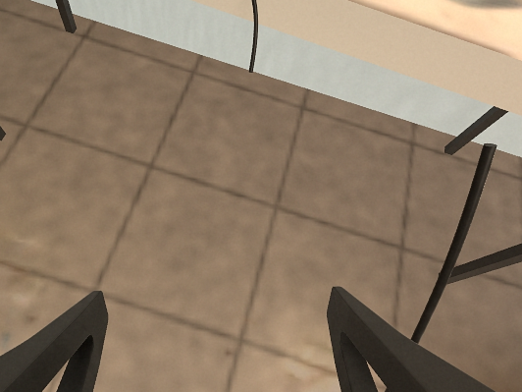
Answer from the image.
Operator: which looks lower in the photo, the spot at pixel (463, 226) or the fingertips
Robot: The fingertips are lower in the photo.
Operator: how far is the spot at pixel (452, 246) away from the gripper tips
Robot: I estimate 241mm.
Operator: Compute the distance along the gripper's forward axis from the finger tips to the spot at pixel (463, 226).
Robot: About 134mm, forward only.
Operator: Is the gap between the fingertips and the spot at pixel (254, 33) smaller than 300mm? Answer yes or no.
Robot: Yes
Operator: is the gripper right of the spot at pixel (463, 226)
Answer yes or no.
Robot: No
